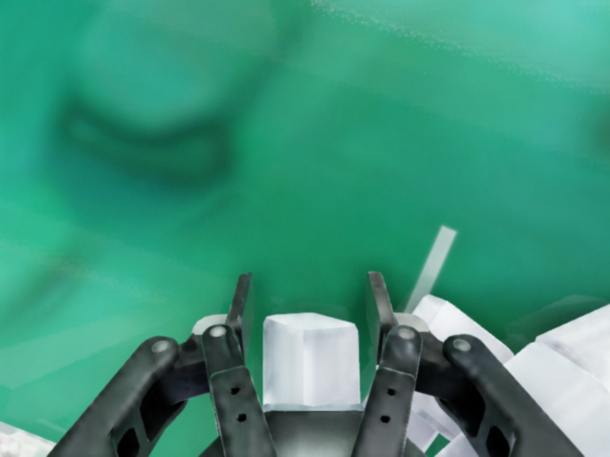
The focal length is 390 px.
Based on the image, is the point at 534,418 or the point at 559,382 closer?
the point at 534,418

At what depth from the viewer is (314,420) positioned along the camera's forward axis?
11.0cm

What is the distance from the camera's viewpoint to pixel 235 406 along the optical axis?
0.347 ft

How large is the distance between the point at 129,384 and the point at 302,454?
0.183 ft

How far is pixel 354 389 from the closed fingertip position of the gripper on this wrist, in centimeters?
5.1

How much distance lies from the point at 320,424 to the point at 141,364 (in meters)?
0.06

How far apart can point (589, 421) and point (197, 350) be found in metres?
0.13

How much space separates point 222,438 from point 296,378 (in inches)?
2.02

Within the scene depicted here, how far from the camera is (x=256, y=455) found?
9.4cm

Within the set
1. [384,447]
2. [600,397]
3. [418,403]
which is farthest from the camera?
[418,403]

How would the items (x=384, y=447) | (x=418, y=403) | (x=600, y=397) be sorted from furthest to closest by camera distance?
(x=418, y=403)
(x=600, y=397)
(x=384, y=447)

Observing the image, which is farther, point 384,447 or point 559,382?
point 559,382

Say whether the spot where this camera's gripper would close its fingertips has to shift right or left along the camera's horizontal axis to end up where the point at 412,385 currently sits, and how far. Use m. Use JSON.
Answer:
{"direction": "right", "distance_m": 0.029}

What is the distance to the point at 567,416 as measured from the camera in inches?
4.91

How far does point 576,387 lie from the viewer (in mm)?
127

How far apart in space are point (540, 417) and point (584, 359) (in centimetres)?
6.7

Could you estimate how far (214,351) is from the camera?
0.423ft

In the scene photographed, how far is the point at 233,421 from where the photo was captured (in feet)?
0.33

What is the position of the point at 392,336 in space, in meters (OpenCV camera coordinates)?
(0.030, 0.038, 0.135)

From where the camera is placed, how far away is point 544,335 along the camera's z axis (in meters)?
0.18

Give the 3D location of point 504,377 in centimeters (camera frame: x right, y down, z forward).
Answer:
(6.1, 4.5, 11.9)

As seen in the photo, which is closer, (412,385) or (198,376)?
(412,385)

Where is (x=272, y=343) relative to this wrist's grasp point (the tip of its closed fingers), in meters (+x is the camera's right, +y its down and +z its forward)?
(-0.016, 0.021, -0.021)

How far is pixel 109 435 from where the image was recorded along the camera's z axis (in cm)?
10.3

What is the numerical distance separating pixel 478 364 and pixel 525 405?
0.02 m

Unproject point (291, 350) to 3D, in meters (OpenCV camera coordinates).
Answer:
(-0.005, 0.047, 0.150)
